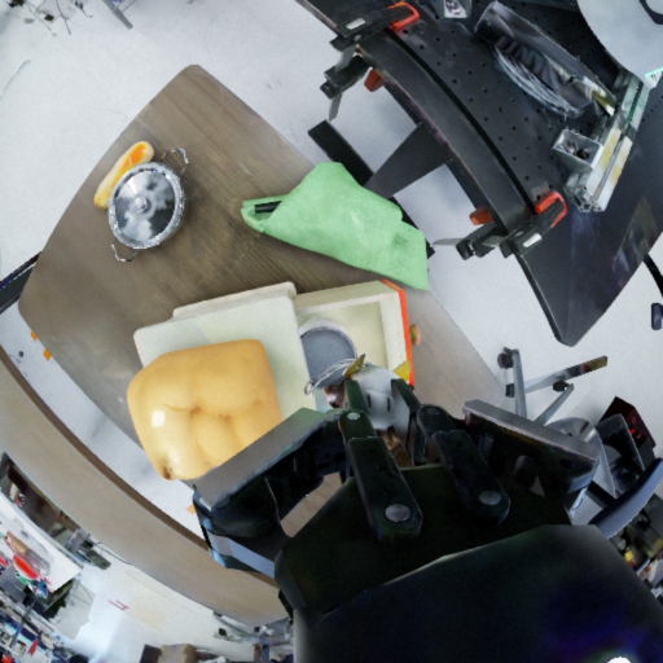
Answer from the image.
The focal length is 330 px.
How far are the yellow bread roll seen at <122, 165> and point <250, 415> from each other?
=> approx. 32.5 centimetres
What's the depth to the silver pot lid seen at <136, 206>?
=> approx. 29.5 centimetres
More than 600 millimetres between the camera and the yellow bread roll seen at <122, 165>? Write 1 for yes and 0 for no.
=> 0
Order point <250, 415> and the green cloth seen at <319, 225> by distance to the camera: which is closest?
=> point <250, 415>
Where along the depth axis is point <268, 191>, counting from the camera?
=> approx. 34.2 centimetres
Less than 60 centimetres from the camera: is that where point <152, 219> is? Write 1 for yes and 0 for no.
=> 1
